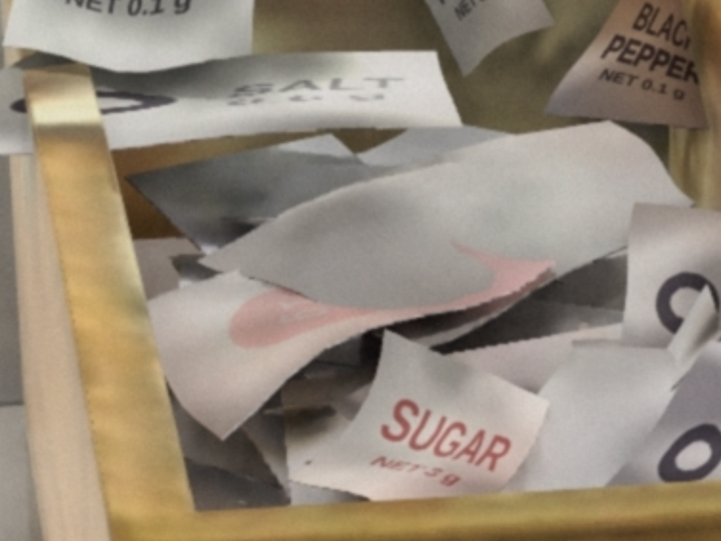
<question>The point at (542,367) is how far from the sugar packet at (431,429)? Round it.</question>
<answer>3 cm</answer>
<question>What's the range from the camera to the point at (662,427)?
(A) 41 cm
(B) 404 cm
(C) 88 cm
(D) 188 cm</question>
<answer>A</answer>
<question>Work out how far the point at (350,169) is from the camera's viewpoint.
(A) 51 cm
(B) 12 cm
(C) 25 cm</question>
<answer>A</answer>
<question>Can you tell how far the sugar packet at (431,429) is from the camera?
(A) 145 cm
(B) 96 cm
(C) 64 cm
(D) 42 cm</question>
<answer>D</answer>
